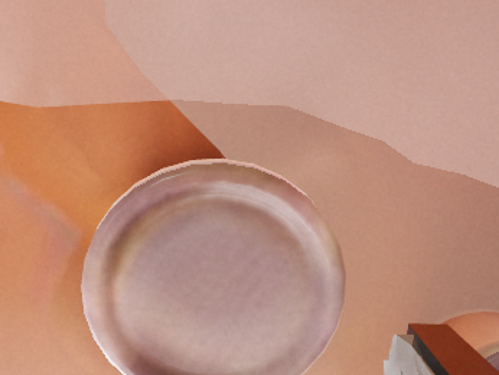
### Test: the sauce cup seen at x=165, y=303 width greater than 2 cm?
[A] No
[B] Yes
[B]

